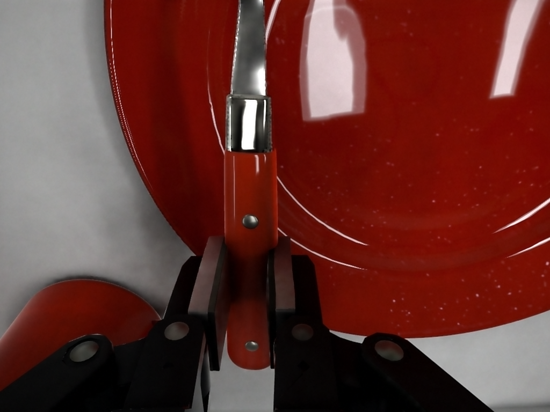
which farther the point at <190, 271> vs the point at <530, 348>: the point at <530, 348>
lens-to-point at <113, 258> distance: 207 millimetres
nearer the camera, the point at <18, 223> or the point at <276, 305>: the point at <276, 305>
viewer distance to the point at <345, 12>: 146 millimetres
